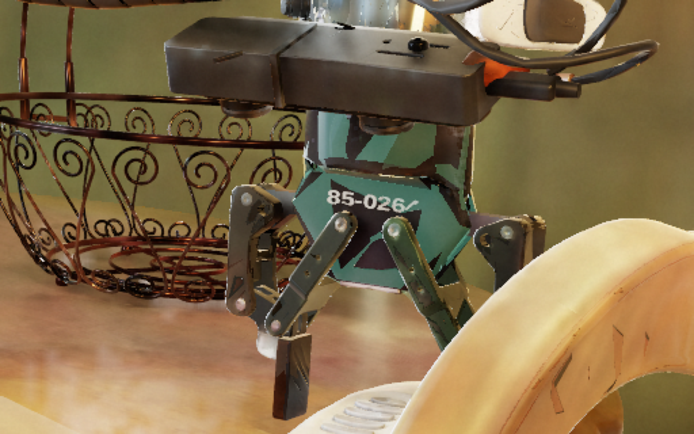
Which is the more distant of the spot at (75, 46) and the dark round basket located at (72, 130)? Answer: spot at (75, 46)
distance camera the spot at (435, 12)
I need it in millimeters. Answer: 608
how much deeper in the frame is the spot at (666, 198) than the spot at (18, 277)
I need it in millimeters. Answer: 973
